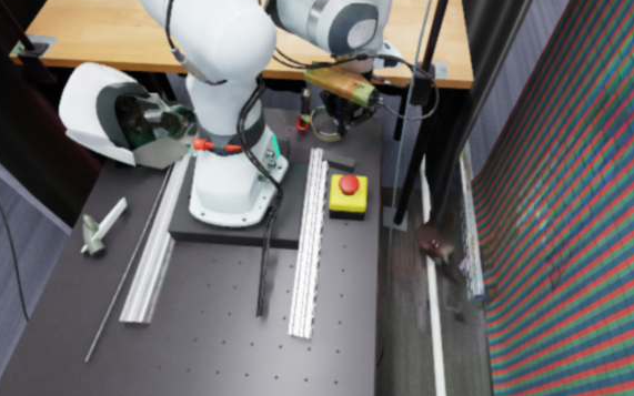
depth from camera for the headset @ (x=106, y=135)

79.5 cm.

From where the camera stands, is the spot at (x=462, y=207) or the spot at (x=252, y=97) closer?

The spot at (x=252, y=97).

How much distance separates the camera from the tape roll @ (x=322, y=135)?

92.6 cm.

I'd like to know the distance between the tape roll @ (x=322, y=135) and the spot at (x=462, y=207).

105.2 cm.

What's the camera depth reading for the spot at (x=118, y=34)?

114.5 cm.

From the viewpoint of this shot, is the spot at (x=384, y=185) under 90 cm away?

No.

